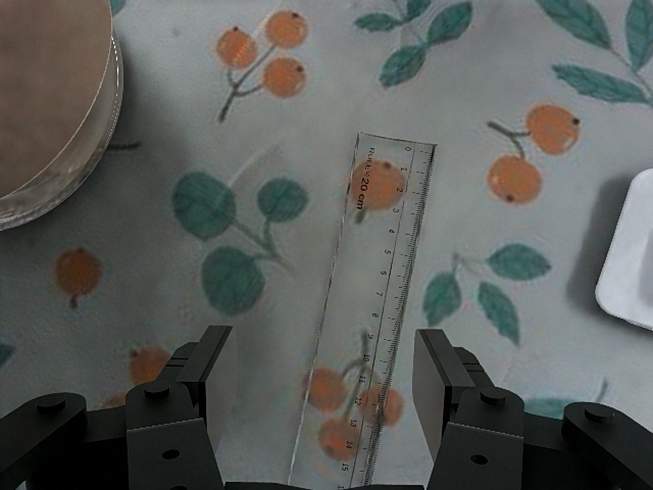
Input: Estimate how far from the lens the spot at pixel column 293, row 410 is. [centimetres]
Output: Around 25.9 centimetres.
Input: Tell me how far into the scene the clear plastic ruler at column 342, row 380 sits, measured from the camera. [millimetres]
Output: 255 millimetres.
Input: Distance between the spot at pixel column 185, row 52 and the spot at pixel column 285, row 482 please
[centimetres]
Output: The distance is about 21.4 centimetres.
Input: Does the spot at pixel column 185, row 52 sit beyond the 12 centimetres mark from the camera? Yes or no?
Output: yes
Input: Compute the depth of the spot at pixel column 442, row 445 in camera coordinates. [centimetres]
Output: Roughly 8.6 centimetres from the viewpoint.
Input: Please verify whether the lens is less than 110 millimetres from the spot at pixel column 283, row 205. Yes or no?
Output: no
